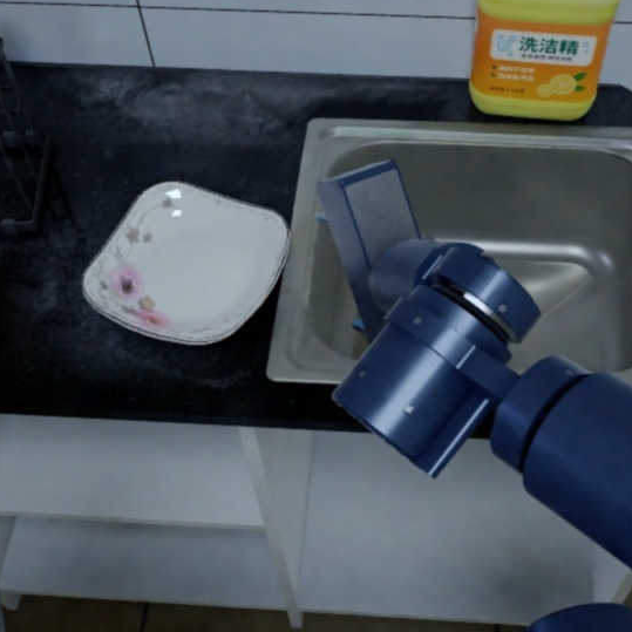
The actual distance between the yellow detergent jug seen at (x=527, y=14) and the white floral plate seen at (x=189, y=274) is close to 45 cm.
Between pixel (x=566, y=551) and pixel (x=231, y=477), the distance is 60 cm.
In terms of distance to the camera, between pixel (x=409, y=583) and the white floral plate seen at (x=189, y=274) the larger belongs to pixel (x=409, y=583).
